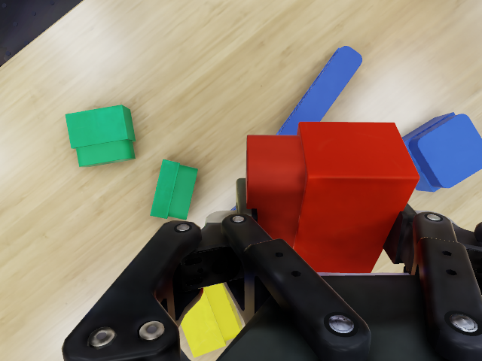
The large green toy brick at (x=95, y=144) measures 0.07 m across.
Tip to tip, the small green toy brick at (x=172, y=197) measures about 0.06 m.
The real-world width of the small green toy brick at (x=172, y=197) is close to 0.04 m.
